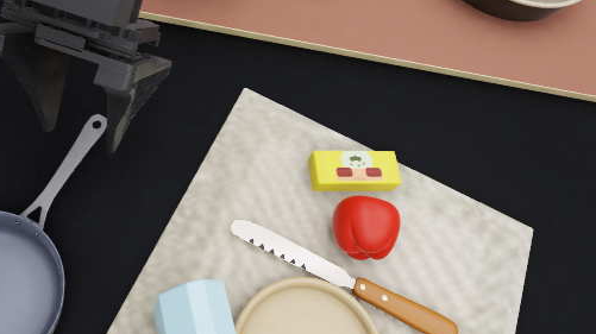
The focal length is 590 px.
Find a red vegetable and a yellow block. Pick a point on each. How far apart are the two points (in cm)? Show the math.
Red vegetable: at (376, 237), depth ≈ 47.1 cm
Yellow block: at (378, 177), depth ≈ 53.2 cm
Gap in the image plane ≈ 4.3 cm
Depth gap = 53.2 − 47.1 = 6.1 cm
Straight-line distance = √(gap in the image plane² + depth gap²) = √(4.3² + 6.1²) = 7.5 cm
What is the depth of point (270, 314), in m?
0.469
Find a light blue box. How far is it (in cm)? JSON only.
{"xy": [182, 328], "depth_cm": 39.4}
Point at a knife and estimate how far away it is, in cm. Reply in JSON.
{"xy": [265, 239], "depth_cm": 50.0}
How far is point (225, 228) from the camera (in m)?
0.503
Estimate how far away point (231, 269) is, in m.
0.487
